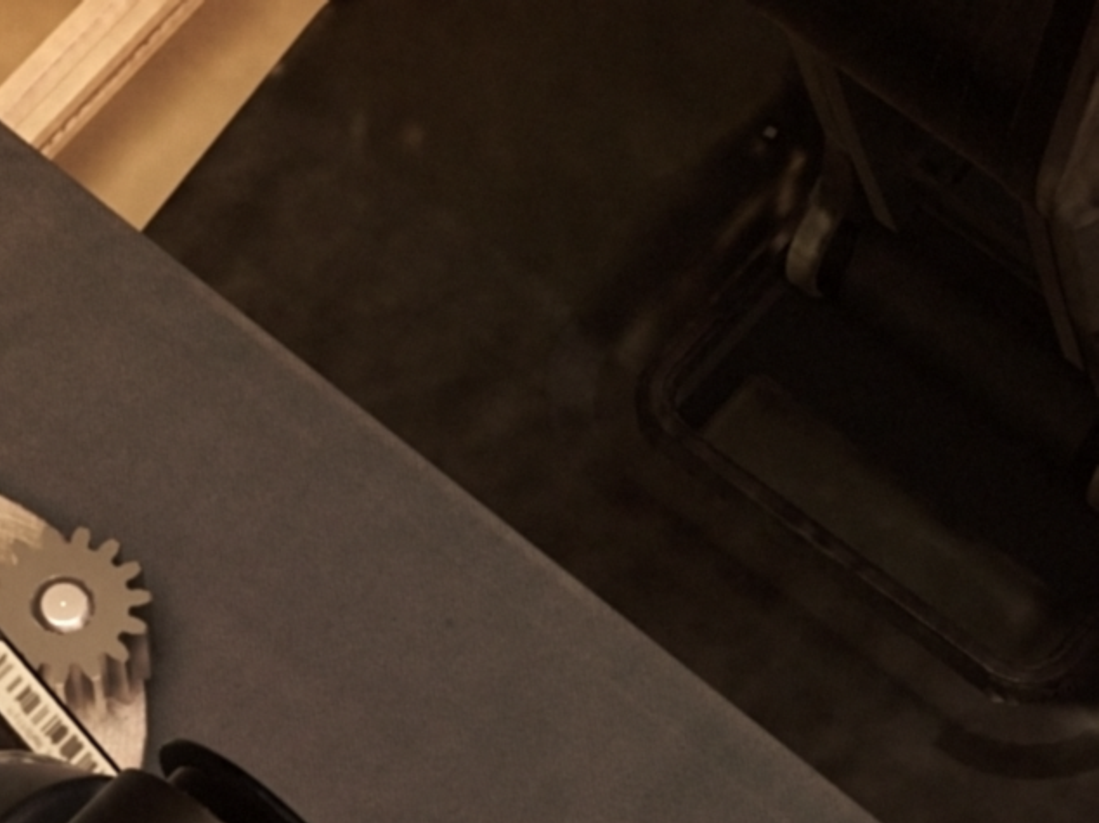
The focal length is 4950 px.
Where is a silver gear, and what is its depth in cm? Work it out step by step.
Position in the image: (108, 650)
Opposite edges: (10, 544), (148, 678)
Apparent span = √((148 - 10)² + (678 - 544)²) = 192 px
Physical span ≈ 4.7 cm
Depth = focal length · physical span / apparent span = 4950 · 4.7 / 192 = 121.2 cm
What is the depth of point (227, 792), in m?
0.89
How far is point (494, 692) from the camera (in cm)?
119.6
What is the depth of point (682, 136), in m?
1.93
